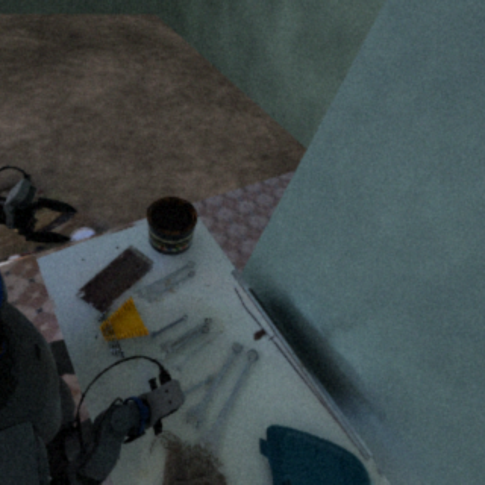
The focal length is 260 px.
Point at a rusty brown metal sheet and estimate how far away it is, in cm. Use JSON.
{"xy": [132, 270], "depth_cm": 78.2}
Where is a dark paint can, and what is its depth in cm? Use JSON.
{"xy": [170, 229], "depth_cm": 78.0}
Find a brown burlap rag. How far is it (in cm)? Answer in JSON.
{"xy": [178, 466], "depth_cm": 54.2}
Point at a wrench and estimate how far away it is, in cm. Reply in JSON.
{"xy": [214, 431], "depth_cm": 59.4}
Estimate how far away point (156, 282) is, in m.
0.775
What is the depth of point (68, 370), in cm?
73.0
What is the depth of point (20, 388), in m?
0.343
